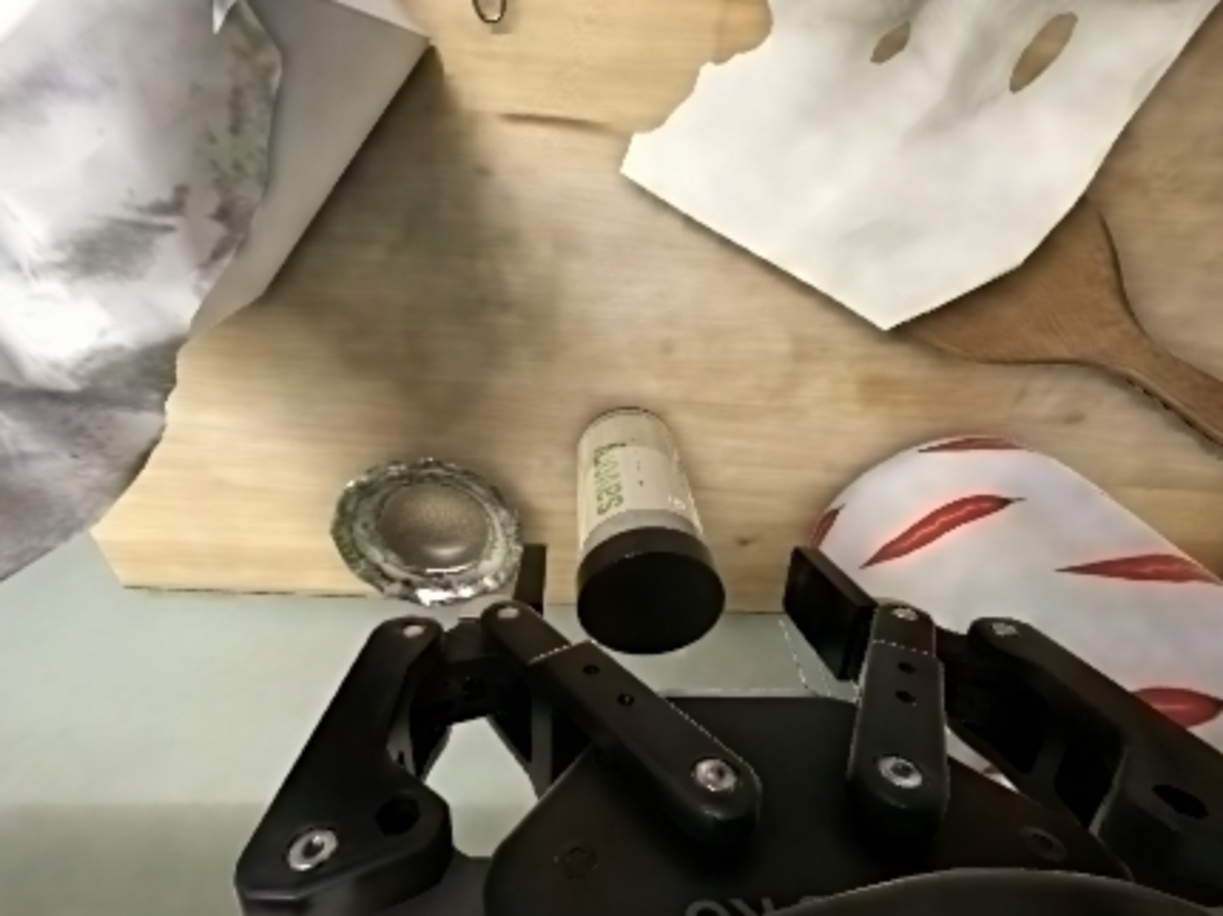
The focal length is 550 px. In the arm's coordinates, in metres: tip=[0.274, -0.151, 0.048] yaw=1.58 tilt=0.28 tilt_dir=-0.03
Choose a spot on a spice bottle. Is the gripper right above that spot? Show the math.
Spice bottle: pixel (649, 470)
Spot straight below the gripper: (654, 520)
Gap right in the picture ≈ 0.002 m
Gap up in the picture ≈ 0.003 m
Picture right, in the arm's axes = (cos(yaw), sin(yaw)) = (cos(1.58), sin(1.58)) = (-0.009, 1.000)
Picture up, in the arm's axes = (-sin(yaw), cos(yaw)) = (-1.000, -0.009)
Move = gap right × picture right + gap up × picture up = 0.002 × (-0.009, 1.000) + 0.003 × (-1.000, -0.009) = (-0.003, 0.002) m
Goal = tip + move = (0.274, -0.151) + (-0.003, 0.002) = (0.271, -0.149) m
Length of the move = √((-0.003)² + 0.002²) = 0.004 m
Lined up (within 0.02 m)? 0.004 < 0.02, so yes
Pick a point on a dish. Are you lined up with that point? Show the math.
Dish: pixel (396, 547)
Spot straight below the gripper: (654, 520)
Gap right in the picture ≈ -0.117 m
Gap up in the picture ≈ -0.077 m
Picture right, in the arm's axes = (cos(yaw), sin(yaw)) = (cos(1.58), sin(1.58)) = (-0.009, 1.000)
Picture up, in the arm's axes = (-sin(yaw), cos(yaw)) = (-1.000, -0.009)
Move = gap right × picture right + gap up × picture up = -0.117 × (-0.009, 1.000) + (-0.077) × (-1.000, -0.009) = (0.078, -0.116) m
Goal = tip + move = (0.274, -0.151) + (0.078, -0.116) = (0.352, -0.267) m
Length of the move = √(0.078² + (-0.116)²) = 0.140 m
Lined up (within 0.02 m)? 0.140 ≥ 0.02, so no
